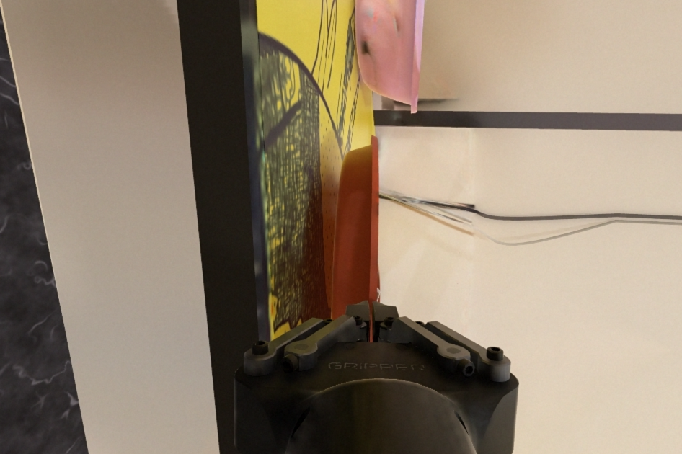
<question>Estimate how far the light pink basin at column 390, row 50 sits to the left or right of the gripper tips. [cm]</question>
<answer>3.0 to the right</answer>
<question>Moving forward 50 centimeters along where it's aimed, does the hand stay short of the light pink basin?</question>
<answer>no</answer>
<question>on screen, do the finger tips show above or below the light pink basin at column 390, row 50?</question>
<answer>below</answer>
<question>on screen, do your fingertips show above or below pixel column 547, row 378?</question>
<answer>above</answer>
